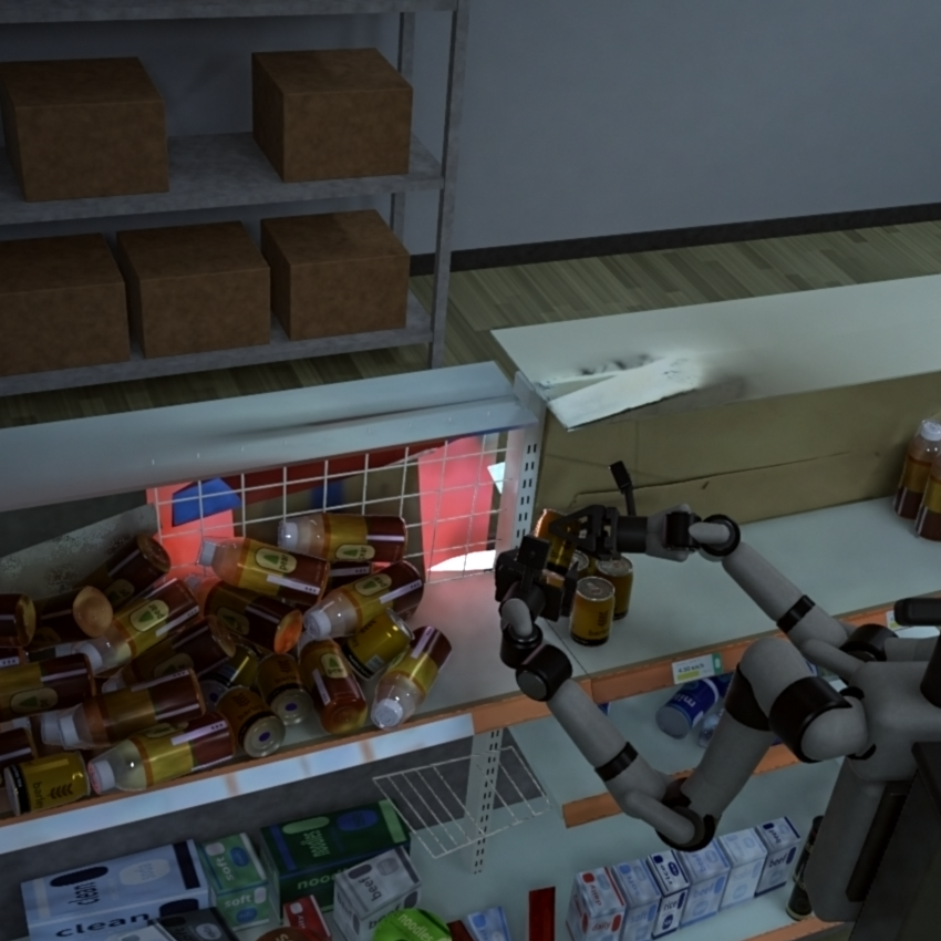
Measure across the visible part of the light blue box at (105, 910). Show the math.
Real span: about 30.7 cm
Edge pixels: (28, 930), (206, 885)
Span in the image = sqrt((206 - 28)^2 + (930 - 885)^2) = 184 px
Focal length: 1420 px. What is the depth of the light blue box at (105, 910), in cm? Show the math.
Distance = focal length * real span / span in the image = 1420 * 30.7 / 184 = 236.9 cm
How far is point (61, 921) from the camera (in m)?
2.495
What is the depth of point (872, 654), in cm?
202.3
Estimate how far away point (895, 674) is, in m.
1.807
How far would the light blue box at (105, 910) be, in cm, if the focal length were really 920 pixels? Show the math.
Distance = focal length * real span / span in the image = 920 * 30.7 / 184 = 153.5 cm
